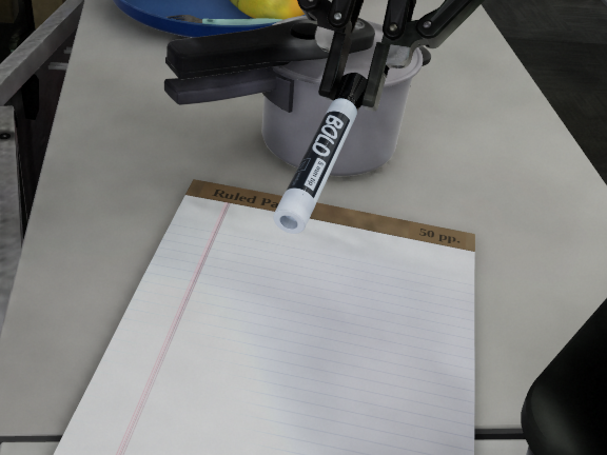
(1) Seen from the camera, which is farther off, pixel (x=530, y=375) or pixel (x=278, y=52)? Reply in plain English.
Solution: Checking pixel (x=530, y=375) against pixel (x=278, y=52), the farther from the camera turns out to be pixel (x=278, y=52).
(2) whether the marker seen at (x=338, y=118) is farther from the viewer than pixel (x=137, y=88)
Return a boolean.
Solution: False
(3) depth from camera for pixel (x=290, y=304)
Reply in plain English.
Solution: The z-distance from the camera to pixel (x=290, y=304) is 0.525 m.
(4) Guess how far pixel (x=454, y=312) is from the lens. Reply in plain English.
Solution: Looking through the camera, pixel (x=454, y=312) is about 0.537 m away.
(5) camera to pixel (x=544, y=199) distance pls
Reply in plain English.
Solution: Pixel (x=544, y=199) is at a depth of 0.667 m.
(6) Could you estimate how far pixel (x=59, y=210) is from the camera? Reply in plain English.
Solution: Pixel (x=59, y=210) lies at roughly 0.589 m from the camera.
